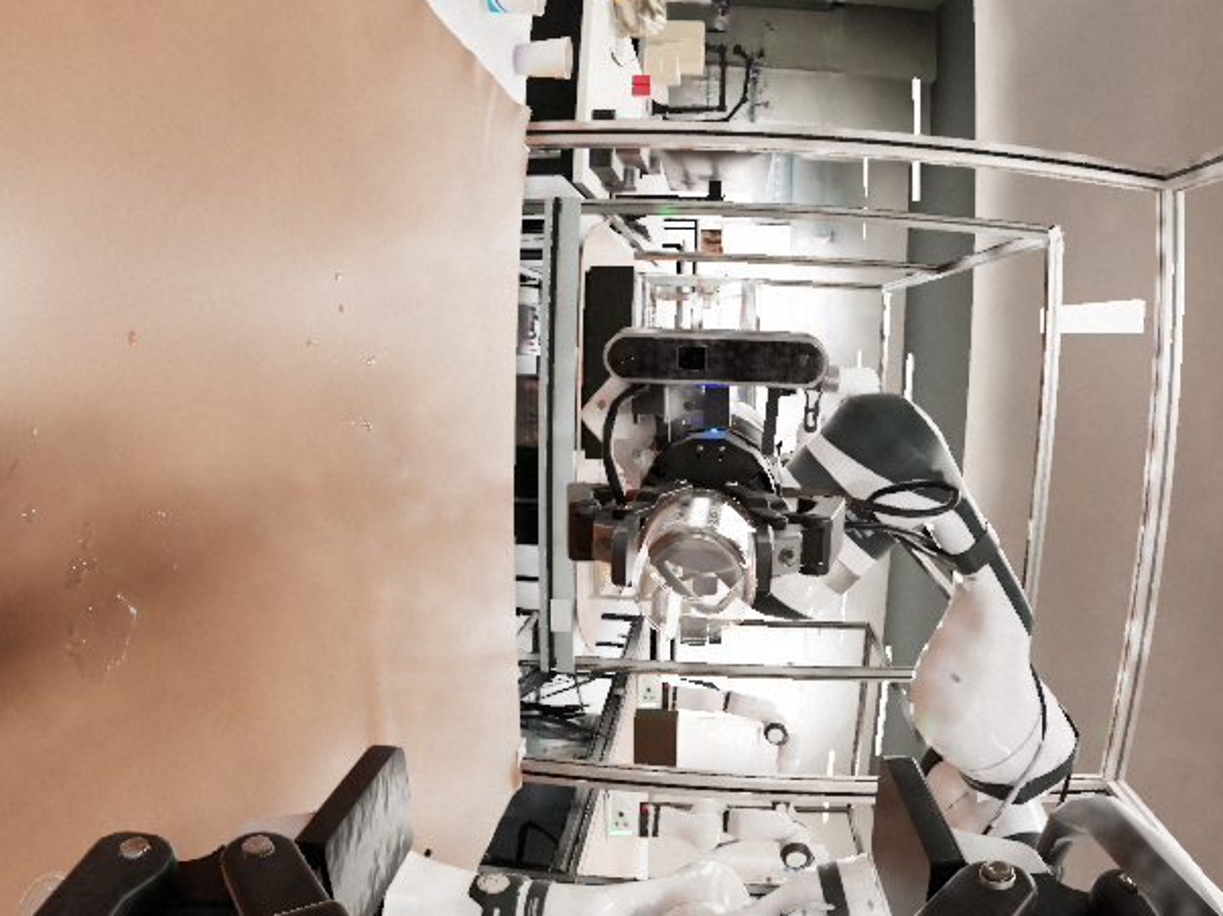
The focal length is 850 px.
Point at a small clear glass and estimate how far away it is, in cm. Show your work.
Position in the image: (679, 553)
Endpoints: (633, 566), (755, 566)
Span in the image = 755 - 633 = 122 px
Real span ≈ 4.2 cm
Distance from the camera = focal length · real span / span in the image = 850 · 4.2 / 122 = 29.3 cm
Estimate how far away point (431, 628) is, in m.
1.020
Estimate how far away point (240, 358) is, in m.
0.559
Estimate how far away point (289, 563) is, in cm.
65.0
